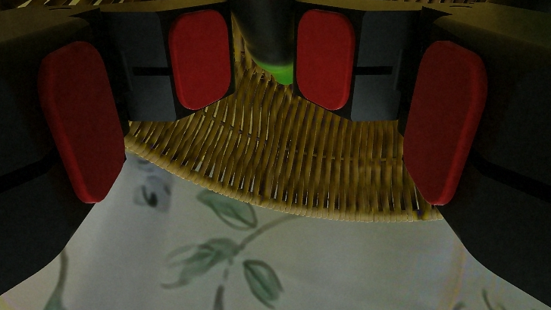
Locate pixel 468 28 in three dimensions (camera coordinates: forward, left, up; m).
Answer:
(0.069, -0.040, 0.026)

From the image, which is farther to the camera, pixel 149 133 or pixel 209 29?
pixel 149 133

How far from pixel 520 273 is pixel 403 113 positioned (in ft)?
0.211

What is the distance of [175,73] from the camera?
0.375ft

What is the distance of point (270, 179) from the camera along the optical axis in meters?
0.194

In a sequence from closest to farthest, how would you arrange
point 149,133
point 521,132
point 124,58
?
1. point 521,132
2. point 124,58
3. point 149,133

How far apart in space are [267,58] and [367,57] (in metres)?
0.058

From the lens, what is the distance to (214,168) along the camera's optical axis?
7.13 inches

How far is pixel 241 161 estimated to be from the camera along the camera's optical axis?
19.1cm

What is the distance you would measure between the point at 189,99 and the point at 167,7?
32mm

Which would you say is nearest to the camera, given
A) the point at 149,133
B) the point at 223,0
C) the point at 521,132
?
the point at 521,132

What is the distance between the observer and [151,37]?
0.108 metres

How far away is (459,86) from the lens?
6.3 centimetres

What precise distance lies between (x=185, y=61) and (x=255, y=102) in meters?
0.089

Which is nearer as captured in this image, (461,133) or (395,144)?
(461,133)

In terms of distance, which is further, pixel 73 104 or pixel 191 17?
pixel 191 17

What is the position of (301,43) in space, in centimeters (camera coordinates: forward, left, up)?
(13.0, -1.0, 4.4)

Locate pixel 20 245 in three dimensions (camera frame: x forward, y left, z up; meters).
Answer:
(0.061, 0.047, -0.017)

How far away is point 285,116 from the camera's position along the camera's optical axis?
0.208 meters

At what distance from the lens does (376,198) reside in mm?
195

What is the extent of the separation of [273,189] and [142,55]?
0.110 metres

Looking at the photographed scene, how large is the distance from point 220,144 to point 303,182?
0.181 feet

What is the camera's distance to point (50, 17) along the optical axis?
0.082 meters
